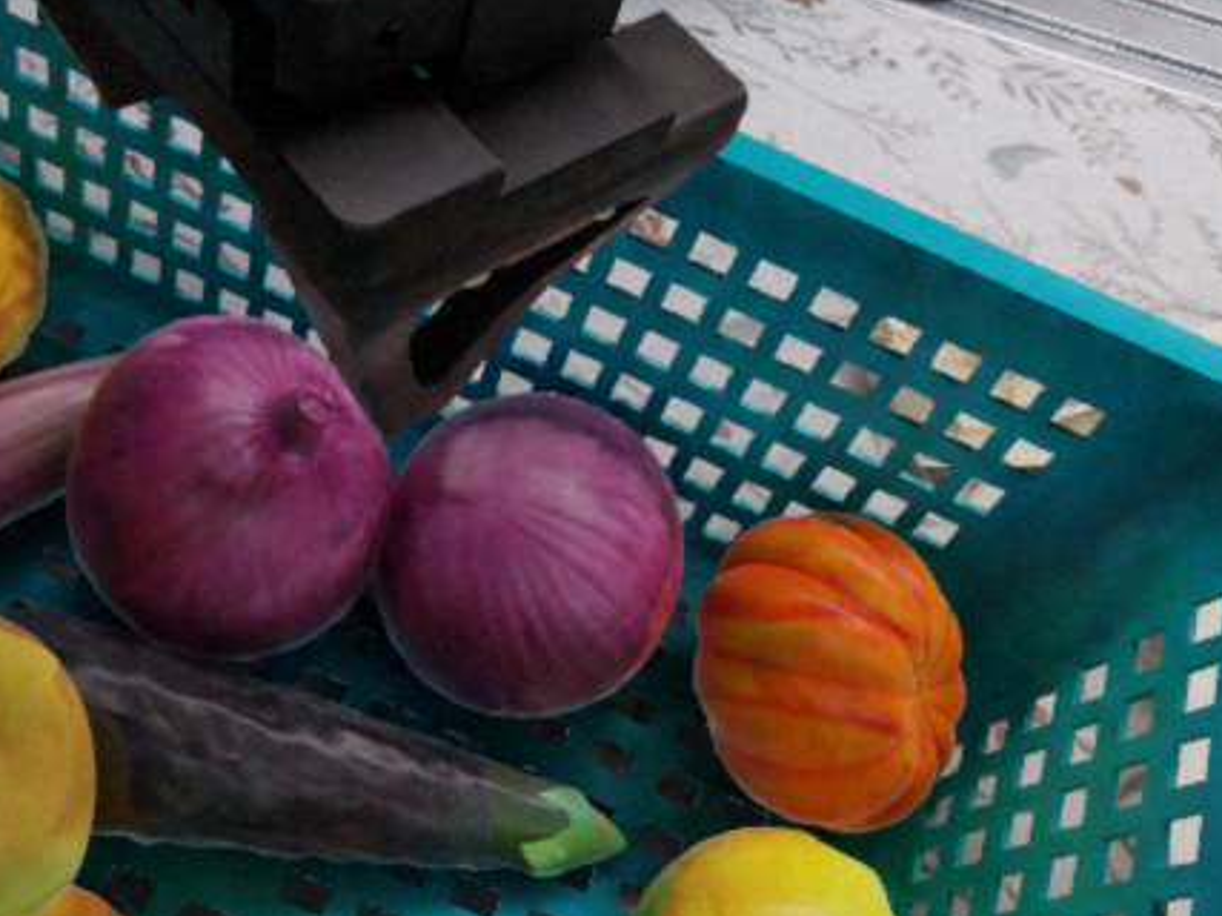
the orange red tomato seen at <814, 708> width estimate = 0.06 m
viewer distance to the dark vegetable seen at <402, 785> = 0.27 m
